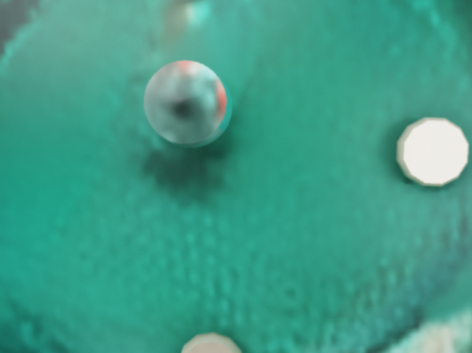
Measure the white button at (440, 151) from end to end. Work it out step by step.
Physical size ≈ 1.6 cm
Edge pixels: (396, 151), (468, 151)
Size in the image = 468 − 396 = 72 px
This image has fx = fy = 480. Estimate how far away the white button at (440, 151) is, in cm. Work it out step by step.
Distance = focal length × physical size / size in the image = 480 × 1.6 / 72 = 10.7 cm
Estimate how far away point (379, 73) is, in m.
0.115
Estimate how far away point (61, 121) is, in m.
0.118
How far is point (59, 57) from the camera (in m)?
0.117
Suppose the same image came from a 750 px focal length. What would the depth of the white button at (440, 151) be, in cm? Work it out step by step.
Distance = focal length × physical size / size in the image = 750 × 1.6 / 72 = 16.7 cm
